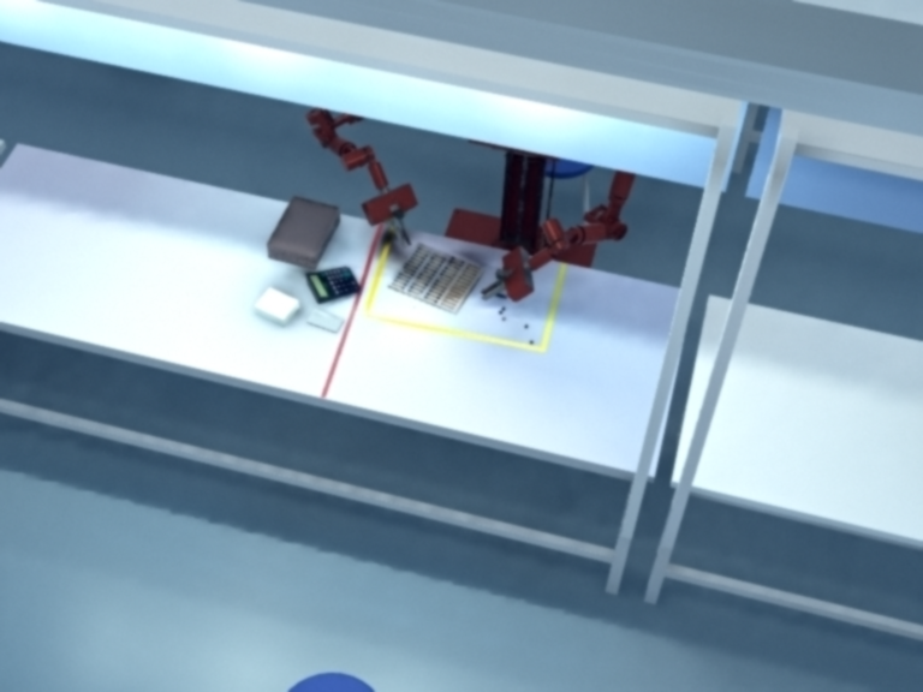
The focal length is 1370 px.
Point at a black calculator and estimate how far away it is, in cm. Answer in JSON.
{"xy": [327, 284], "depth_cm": 433.1}
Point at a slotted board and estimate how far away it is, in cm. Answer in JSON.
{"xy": [404, 281], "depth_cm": 437.3}
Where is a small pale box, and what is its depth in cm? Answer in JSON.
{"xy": [279, 305], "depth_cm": 425.0}
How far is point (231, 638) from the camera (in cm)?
439.7
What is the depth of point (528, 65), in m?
3.011
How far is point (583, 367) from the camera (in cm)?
419.2
